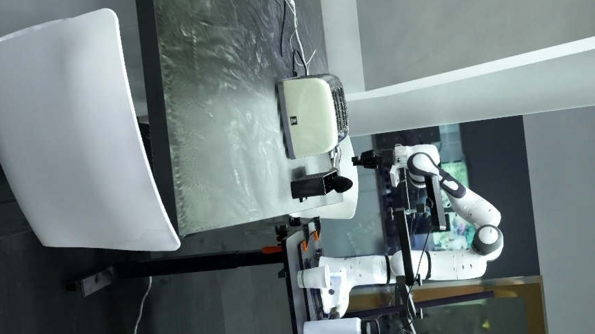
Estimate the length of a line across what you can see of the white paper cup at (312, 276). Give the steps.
Physical span: about 13.0 cm
Endpoints: (297, 276), (330, 276)
Span in pixels = 330 - 297 = 33 px
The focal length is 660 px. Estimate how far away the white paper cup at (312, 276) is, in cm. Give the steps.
Depth = focal length * physical span / span in pixels = 660 * 13.0 / 33 = 260.0 cm
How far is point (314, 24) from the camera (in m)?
2.845
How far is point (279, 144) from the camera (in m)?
2.064
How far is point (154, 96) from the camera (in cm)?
127.7
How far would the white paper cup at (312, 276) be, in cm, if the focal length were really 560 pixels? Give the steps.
Depth = focal length * physical span / span in pixels = 560 * 13.0 / 33 = 220.6 cm
